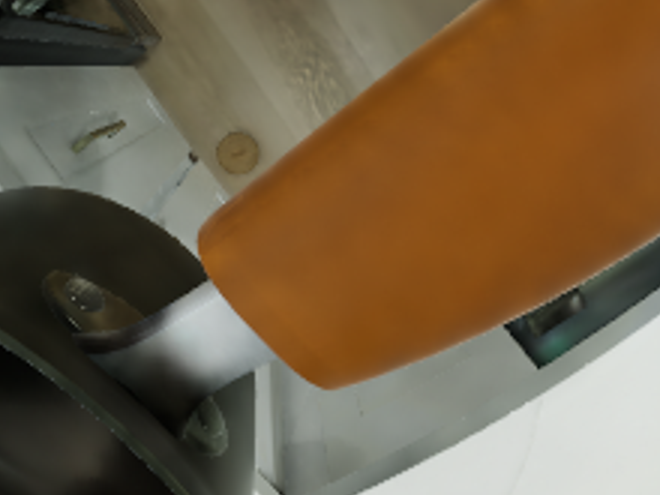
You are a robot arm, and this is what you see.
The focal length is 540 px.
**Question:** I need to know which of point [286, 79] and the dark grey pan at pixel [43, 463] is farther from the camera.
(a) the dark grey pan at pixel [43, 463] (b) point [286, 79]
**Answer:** b

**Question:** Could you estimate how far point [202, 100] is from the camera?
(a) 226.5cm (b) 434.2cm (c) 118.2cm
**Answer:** c

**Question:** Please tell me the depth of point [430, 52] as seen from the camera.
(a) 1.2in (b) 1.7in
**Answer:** b

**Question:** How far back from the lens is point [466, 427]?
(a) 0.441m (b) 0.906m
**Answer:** a

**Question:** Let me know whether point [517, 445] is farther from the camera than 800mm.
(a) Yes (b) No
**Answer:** b

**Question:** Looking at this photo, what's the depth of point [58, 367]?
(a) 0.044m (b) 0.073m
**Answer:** b

